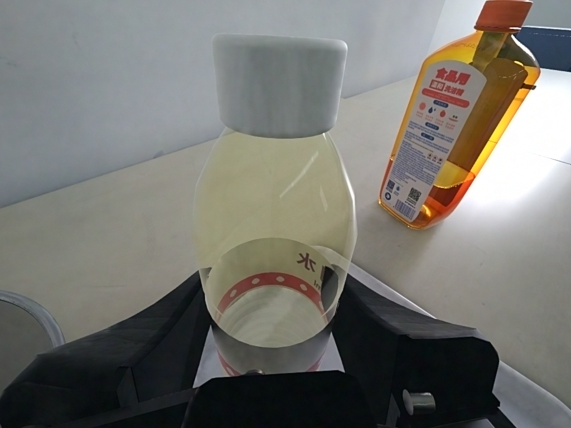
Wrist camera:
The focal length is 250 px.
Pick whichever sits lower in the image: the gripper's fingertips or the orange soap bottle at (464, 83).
the gripper's fingertips
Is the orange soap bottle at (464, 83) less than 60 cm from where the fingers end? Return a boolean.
true
